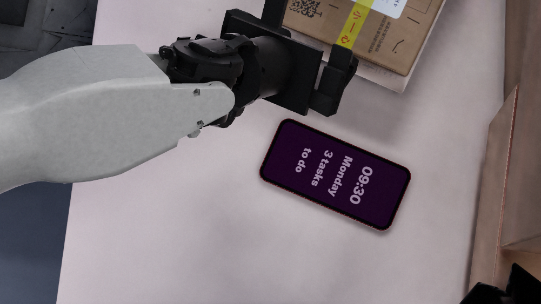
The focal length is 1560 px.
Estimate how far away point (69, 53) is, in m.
1.346
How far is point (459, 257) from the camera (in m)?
1.698
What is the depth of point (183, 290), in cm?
170.7
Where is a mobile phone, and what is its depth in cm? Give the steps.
Position in the image: (354, 192)
Opposite edges: (269, 146), (400, 202)
Size in the image = √((400 − 269)² + (202 − 146)²) = 142 px
True size ≈ 15.7 cm
Distance from the camera = focal length × true size / size in the image = 1560 × 15.7 / 142 = 172.5 cm
